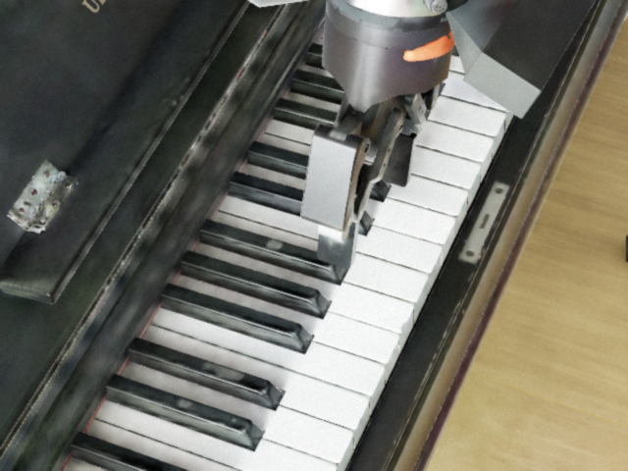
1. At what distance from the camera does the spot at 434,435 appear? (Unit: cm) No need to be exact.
About 95cm
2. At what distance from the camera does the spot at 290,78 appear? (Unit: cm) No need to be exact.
About 103cm
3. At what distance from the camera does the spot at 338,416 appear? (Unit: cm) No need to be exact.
About 87cm
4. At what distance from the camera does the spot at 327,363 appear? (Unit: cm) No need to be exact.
About 90cm
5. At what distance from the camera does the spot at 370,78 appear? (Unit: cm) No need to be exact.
About 83cm
